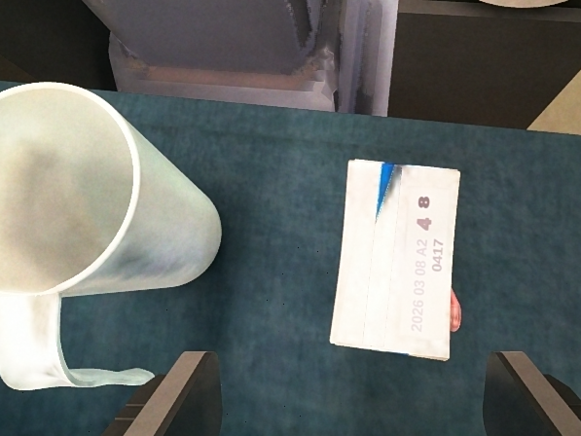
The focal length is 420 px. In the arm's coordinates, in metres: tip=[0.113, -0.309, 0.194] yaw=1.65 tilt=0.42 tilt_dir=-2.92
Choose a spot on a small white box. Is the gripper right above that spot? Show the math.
Small white box: at (396, 279)
Where the gripper would land: (361, 338)
Error right in the image ≈ 0.013 m
Error up in the image ≈ 0.028 m
Image right, in the arm's axes = (cos(yaw), sin(yaw)) = (cos(1.65), sin(1.65)) = (-0.079, 0.997)
Image up, in the arm's axes = (-sin(yaw), cos(yaw)) = (-0.997, -0.079)
Move = error right · image right + error up · image up = 0.013 · (-0.079, 0.997) + 0.028 · (-0.997, -0.079) = (-0.029, 0.011) m
Goal = tip + move = (0.113, -0.309) + (-0.029, 0.011) = (0.084, -0.298) m
Length of the move = √((-0.029)² + 0.011²) = 0.031 m
Lined up (within 0.02 m)? 0.031 ≥ 0.02, so no
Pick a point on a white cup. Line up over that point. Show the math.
White cup: at (124, 227)
Where the gripper would land: (361, 338)
Error right in the image ≈ -0.079 m
Error up in the image ≈ 0.046 m
Image right, in the arm's axes = (cos(yaw), sin(yaw)) = (cos(1.65), sin(1.65)) = (-0.079, 0.997)
Image up, in the arm's axes = (-sin(yaw), cos(yaw)) = (-0.997, -0.079)
Move = error right · image right + error up · image up = -0.079 · (-0.079, 0.997) + 0.046 · (-0.997, -0.079) = (-0.040, -0.082) m
Goal = tip + move = (0.113, -0.309) + (-0.040, -0.082) = (0.073, -0.391) m
Length of the move = √((-0.040)² + (-0.082)²) = 0.091 m
Lined up already (within 0.02 m)? 0.091 ≥ 0.02, so no
